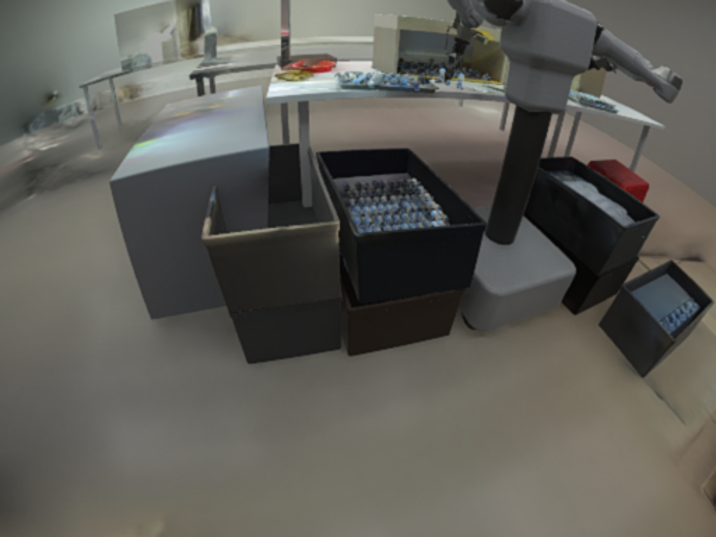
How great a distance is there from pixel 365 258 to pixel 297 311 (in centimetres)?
27.3

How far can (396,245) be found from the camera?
934 millimetres

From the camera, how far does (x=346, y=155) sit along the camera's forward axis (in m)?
1.35

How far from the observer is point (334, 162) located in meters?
1.36

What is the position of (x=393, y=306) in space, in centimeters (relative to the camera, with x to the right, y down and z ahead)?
(10.9, 11.8, 107.3)

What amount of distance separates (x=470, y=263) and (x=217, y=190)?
0.81 meters

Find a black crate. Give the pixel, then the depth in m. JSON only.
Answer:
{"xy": [588, 225], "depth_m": 1.209}

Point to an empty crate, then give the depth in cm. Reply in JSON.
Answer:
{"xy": [298, 271], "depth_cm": 92.9}

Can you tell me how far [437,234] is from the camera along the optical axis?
0.94 m

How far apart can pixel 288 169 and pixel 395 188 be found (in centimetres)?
43.1

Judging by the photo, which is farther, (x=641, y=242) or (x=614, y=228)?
(x=641, y=242)

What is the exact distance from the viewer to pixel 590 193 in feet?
4.63

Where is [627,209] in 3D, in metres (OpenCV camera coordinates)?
(1.280, -0.283, 1.322)

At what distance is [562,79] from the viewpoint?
2.856 feet

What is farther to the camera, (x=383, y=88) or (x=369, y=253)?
(x=383, y=88)

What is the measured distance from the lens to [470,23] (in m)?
1.05

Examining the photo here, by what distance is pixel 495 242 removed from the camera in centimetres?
131.0

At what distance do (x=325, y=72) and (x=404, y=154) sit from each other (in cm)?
52.0

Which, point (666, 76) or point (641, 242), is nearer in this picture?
point (666, 76)
